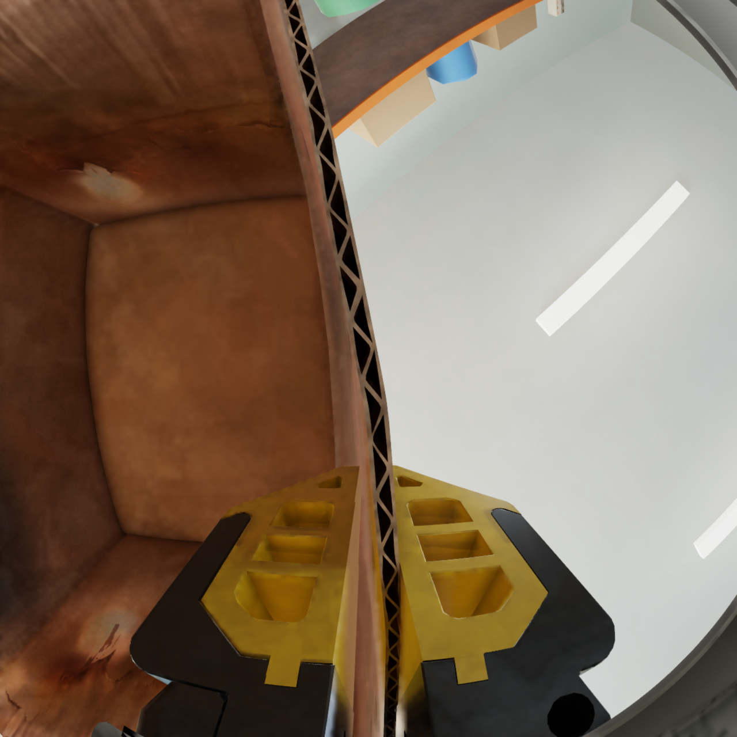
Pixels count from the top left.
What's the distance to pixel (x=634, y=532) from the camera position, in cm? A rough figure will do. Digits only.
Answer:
122
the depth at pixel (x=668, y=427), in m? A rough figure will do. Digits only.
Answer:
1.22
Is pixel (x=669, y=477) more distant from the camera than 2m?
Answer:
No.
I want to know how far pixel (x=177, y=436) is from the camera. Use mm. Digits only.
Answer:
368
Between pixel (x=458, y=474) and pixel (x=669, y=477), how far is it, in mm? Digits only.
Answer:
1042
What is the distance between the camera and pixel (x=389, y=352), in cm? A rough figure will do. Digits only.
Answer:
177
